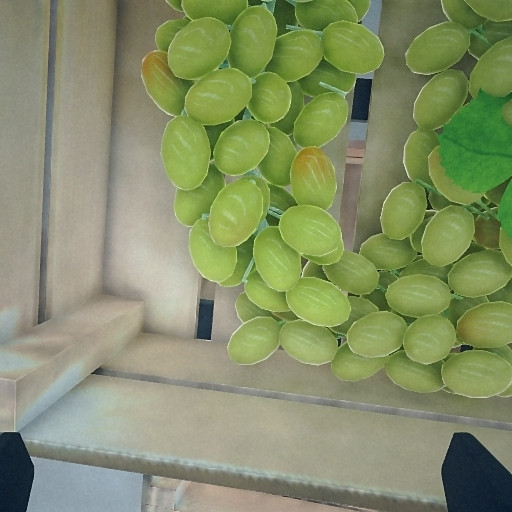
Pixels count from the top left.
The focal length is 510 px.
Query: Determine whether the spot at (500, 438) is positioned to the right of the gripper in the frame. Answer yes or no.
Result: Yes.
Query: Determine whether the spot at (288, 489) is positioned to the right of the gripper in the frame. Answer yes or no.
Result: Yes.
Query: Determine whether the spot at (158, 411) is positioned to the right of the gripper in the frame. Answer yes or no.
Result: No.
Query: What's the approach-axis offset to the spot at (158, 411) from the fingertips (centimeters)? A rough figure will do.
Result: 6 cm along the approach axis.
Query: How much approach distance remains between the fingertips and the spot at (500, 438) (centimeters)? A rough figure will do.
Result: It's 6 cm.
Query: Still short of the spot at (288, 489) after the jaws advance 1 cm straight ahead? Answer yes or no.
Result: Yes.
